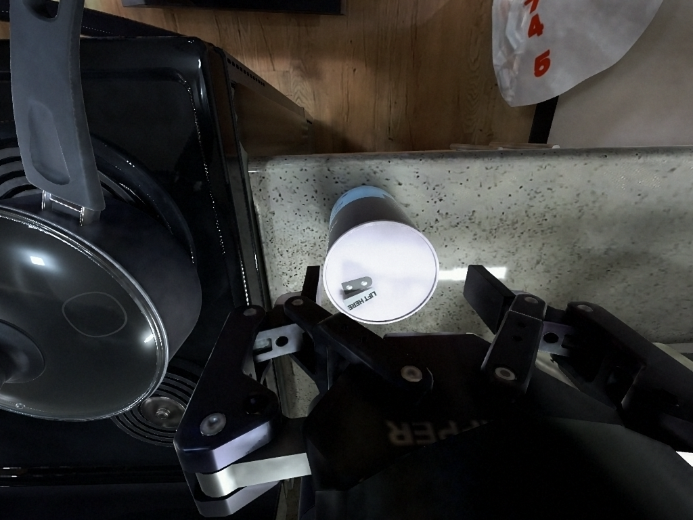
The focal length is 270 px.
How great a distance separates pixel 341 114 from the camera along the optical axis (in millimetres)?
1046

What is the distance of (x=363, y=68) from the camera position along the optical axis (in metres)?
0.986

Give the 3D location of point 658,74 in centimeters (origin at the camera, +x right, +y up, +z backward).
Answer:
(74.1, 44.0, -64.8)

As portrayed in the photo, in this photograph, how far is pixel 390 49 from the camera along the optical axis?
0.963 metres

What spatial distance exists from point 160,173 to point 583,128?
1.142 metres

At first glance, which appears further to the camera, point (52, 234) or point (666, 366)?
point (52, 234)

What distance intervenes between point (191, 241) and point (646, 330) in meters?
0.626

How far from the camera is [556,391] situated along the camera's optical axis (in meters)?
0.076

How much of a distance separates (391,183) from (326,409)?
0.899 feet

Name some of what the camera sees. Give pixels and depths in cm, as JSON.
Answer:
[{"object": "blue salt canister", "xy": [369, 281], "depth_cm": 20.4}, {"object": "grey pot", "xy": [78, 199], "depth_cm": 17.5}]

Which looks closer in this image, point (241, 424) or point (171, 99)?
point (241, 424)

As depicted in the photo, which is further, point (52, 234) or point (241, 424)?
point (52, 234)

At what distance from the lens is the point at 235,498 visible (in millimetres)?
69

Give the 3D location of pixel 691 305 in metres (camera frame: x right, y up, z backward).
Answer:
(0.486, -0.063, -0.384)

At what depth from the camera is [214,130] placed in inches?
9.20

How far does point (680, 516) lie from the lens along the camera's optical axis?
0.030 meters

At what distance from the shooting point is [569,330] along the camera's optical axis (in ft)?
0.362

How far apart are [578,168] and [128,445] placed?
712 mm
